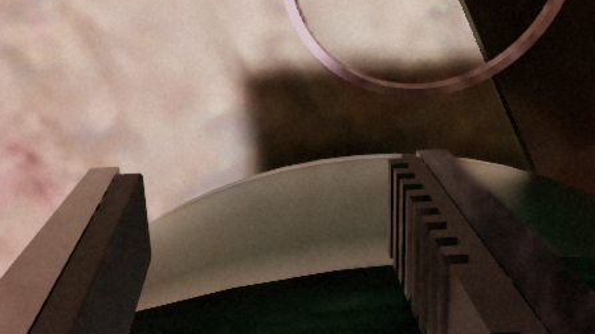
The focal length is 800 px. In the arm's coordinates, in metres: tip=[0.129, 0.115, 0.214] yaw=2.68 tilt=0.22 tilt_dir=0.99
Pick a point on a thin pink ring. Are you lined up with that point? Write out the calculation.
Thin pink ring: pixel (542, 16)
Where the gripper would land: above the picture
Offset right in the picture ≈ 0.080 m
Offset up in the picture ≈ -0.029 m
Picture right, in the arm's axes = (cos(yaw), sin(yaw)) = (cos(2.68), sin(2.68)) = (-0.895, 0.445)
Picture up, in the arm's axes = (-sin(yaw), cos(yaw)) = (-0.445, -0.895)
Move = offset right × picture right + offset up × picture up = 0.080 × (-0.895, 0.445) + (-0.029) × (-0.445, -0.895) = (-0.059, 0.062) m
Goal = tip + move = (0.129, 0.115) + (-0.059, 0.062) = (0.070, 0.177) m
Distance to move = √((-0.059)² + 0.062²) = 0.086 m
Lined up (within 0.02 m)? 0.086 ≥ 0.02, so no
